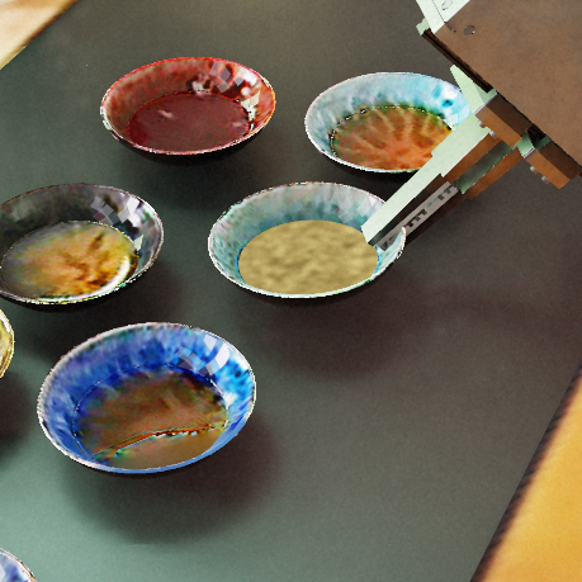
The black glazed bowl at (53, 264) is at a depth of 707 millimetres.
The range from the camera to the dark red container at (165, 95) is 809 millimetres.
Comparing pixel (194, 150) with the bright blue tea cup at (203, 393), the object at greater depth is pixel (194, 150).
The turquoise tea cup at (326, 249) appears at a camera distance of 702 millimetres.
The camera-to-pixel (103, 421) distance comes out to 630 millimetres.
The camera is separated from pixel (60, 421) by 625 millimetres.
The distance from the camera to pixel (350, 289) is 657 millimetres.
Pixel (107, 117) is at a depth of 775 millimetres.
